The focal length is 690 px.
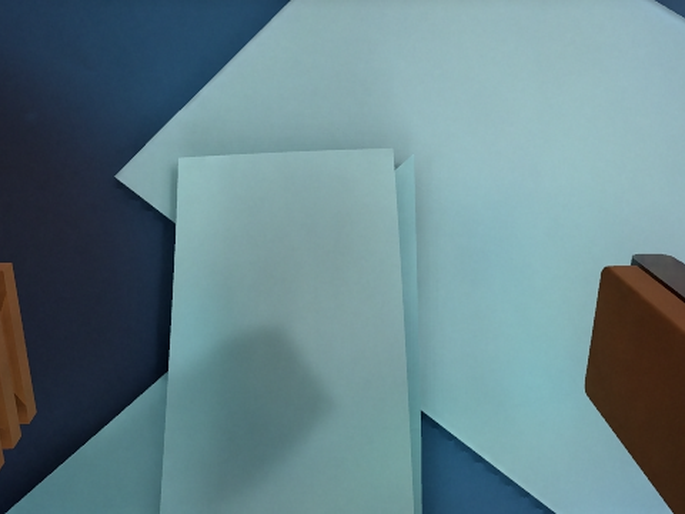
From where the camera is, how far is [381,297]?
119 mm

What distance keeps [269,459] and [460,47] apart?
9.4cm

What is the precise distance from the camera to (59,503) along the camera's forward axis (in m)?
0.11

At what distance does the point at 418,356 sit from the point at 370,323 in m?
0.01

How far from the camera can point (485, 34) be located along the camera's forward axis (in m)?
0.15

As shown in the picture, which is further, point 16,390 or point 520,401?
point 520,401

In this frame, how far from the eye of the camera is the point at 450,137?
0.14 m

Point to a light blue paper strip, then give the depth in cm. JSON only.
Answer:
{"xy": [313, 283], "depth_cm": 12.0}

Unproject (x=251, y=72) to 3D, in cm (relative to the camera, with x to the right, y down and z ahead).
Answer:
(-1.9, -3.8, 14.3)

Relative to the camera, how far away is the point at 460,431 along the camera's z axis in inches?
4.76

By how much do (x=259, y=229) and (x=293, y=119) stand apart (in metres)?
0.03

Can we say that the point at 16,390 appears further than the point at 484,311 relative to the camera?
No

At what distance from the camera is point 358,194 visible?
12.7 cm

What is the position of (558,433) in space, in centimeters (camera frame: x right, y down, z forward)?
(3.8, 3.1, 12.2)

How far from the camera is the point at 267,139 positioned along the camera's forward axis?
0.14m

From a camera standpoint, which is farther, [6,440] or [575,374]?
[575,374]

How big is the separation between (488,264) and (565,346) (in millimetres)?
20

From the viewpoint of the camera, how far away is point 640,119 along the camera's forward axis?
14.5cm
